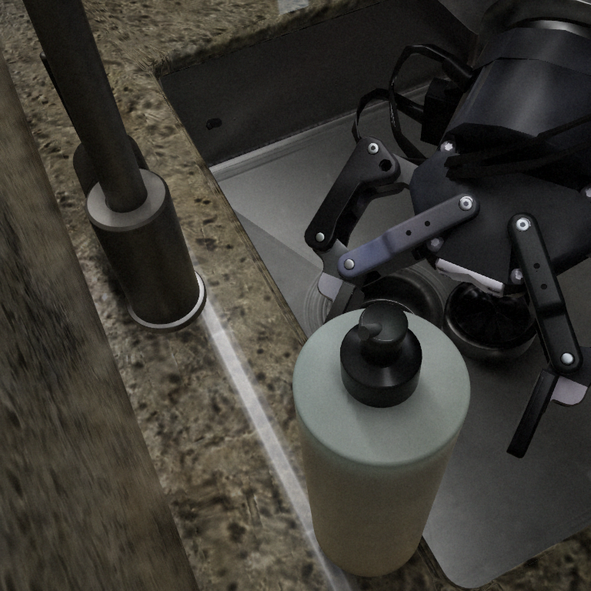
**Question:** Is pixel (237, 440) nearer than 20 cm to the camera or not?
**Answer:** No.

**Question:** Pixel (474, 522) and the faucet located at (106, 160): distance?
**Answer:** 39.1 cm.

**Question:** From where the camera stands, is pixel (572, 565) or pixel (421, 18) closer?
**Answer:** Pixel (572, 565).

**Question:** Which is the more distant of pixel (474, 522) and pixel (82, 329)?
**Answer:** Pixel (474, 522).

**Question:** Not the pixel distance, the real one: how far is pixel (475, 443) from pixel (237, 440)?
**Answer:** 24.7 cm.

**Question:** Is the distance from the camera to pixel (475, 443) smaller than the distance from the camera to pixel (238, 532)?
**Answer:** No.

